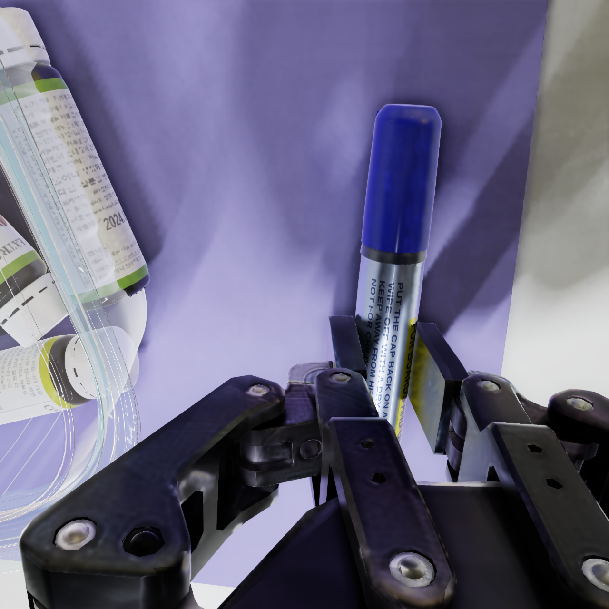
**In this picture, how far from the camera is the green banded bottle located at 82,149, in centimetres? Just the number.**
15.1

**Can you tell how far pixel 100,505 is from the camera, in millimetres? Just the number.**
86

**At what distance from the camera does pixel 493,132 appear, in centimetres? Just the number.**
15.3

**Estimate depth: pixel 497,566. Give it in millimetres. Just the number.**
82

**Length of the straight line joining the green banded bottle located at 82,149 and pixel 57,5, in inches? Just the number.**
1.6

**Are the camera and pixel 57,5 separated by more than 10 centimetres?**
yes

